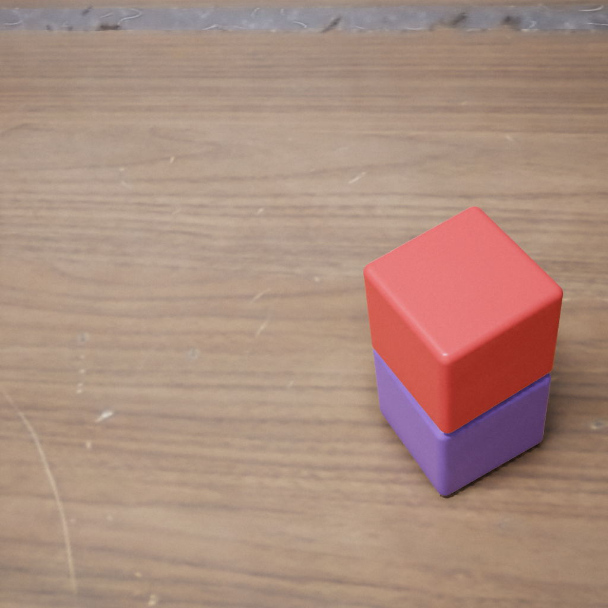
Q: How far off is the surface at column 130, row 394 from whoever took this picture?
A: Approximately 14.8 inches.
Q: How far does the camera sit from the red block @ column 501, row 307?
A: Approximately 10.9 inches.
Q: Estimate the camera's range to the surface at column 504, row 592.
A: Approximately 12.4 inches.
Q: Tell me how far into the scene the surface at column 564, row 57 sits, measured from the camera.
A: Approximately 17.9 inches.
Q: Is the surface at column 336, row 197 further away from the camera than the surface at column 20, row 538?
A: Yes.
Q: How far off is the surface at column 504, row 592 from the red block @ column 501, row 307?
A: Approximately 3.8 inches.
